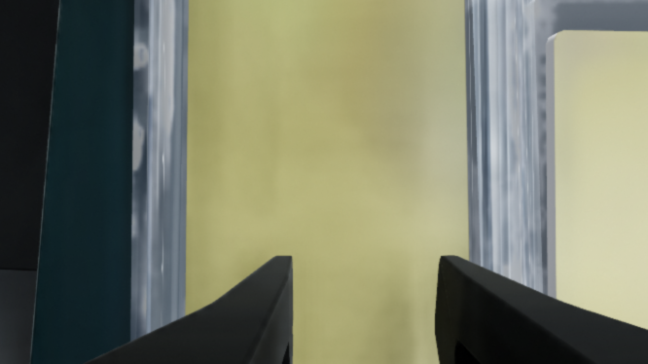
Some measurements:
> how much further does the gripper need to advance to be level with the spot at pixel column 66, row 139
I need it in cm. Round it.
8 cm
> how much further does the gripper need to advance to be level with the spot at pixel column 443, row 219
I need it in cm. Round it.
2 cm
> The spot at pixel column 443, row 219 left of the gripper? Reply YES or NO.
NO
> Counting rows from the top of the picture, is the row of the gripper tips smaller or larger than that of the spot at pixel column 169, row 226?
larger
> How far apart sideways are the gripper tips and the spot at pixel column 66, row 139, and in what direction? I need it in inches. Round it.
3 in left
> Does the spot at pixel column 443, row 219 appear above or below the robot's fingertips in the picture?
above
